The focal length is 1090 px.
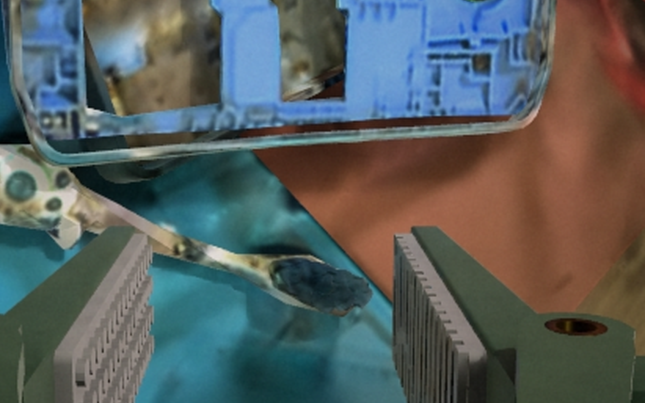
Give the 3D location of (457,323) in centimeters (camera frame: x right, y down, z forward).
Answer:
(1.6, 1.4, 12.8)

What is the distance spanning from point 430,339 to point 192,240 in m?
0.10

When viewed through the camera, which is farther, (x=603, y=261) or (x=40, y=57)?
(x=603, y=261)

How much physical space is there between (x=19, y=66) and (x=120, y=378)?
76mm

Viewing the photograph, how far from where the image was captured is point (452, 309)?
13.4 centimetres

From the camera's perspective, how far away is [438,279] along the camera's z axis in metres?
0.15

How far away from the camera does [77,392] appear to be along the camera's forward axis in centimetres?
11.8

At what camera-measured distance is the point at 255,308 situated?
9.92 inches

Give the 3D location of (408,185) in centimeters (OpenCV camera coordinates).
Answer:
(2.1, -0.4, 26.7)

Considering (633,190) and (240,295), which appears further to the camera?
(633,190)

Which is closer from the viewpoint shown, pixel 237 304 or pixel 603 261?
pixel 237 304

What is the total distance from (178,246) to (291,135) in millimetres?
34

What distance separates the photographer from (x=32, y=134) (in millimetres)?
199

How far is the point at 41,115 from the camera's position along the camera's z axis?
204 mm

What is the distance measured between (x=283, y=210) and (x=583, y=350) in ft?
0.51

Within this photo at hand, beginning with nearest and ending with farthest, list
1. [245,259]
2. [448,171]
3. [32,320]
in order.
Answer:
[32,320], [245,259], [448,171]

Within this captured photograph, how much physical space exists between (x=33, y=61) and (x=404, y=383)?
0.09 m

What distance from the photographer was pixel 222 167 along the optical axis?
240 millimetres

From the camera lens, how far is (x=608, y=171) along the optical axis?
300mm

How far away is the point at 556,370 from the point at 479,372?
2.4cm

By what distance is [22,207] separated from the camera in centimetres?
20.9

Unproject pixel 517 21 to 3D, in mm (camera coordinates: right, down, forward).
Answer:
(45, -42, 254)

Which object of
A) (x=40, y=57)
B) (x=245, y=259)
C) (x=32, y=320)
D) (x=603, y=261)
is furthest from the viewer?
(x=603, y=261)
